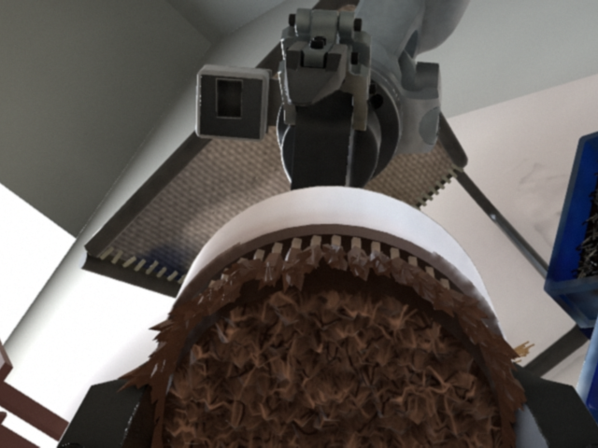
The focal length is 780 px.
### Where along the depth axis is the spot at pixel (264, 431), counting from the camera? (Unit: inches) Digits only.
6.7

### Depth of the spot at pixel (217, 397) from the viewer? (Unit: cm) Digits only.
16.8

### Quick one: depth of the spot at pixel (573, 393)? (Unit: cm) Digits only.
16.6

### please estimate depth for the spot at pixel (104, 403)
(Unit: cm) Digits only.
16.3

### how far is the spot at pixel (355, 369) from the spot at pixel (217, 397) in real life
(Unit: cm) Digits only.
3.1

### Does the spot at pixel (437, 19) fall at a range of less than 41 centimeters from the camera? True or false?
False.

